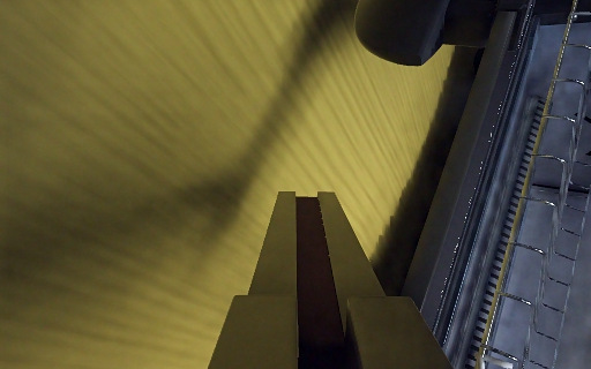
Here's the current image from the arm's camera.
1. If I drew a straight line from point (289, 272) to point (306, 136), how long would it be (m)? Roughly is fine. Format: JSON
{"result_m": 0.09}
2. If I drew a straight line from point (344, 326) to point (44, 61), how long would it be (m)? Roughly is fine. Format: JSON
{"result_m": 0.07}
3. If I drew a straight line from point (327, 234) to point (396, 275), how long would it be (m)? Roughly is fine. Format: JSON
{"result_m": 0.19}
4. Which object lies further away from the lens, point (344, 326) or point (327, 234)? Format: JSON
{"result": "point (327, 234)"}
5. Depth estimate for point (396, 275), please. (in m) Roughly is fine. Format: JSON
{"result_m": 0.24}
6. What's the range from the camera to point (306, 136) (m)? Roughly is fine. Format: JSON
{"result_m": 0.13}
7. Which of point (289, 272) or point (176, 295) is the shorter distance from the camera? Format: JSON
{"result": "point (289, 272)"}
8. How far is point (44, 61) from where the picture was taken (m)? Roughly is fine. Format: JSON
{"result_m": 0.07}
